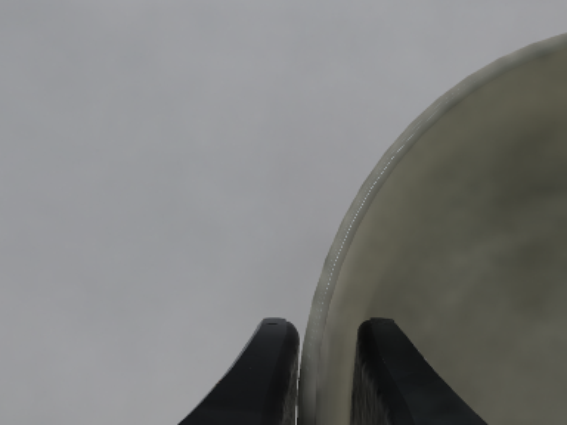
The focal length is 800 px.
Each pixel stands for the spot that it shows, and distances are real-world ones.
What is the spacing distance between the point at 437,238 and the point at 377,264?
18mm

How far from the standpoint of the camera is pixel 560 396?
0.157 metres

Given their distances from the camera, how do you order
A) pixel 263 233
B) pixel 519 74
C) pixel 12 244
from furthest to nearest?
pixel 263 233
pixel 12 244
pixel 519 74

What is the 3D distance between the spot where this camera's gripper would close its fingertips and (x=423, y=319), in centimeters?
3.5

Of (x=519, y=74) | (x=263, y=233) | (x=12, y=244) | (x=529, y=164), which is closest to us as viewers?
(x=519, y=74)

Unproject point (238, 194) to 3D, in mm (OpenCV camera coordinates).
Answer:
(-25, -10, 439)

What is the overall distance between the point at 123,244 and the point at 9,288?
0.200ft

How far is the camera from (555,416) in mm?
156

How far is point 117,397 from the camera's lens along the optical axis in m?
0.432

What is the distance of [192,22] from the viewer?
42.4 centimetres

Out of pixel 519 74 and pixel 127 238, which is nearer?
pixel 519 74

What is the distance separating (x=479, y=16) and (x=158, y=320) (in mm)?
254

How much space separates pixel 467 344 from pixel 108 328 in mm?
304

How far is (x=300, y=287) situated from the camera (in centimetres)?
45.3

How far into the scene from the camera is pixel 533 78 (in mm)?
126

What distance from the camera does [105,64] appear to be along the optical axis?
16.32 inches

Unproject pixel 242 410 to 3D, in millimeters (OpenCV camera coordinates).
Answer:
(-4, 21, 86)

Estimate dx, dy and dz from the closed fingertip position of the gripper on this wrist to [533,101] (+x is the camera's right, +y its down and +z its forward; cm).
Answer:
(3.6, -4.2, 1.1)

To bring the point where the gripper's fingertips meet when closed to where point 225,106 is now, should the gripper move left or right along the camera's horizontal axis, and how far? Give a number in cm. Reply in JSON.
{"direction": "left", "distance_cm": 3.8}

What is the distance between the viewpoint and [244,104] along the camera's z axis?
0.435 metres

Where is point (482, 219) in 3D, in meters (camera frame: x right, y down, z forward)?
(0.038, 0.001, 0.153)

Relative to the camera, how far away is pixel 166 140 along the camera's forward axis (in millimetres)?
426

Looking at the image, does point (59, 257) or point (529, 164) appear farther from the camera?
point (59, 257)

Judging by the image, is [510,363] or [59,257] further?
[59,257]

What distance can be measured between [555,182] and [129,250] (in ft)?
1.001

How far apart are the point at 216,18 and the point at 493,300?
30.6 centimetres

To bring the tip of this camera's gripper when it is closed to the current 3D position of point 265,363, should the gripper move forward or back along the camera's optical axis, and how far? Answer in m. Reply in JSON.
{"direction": "back", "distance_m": 0.023}
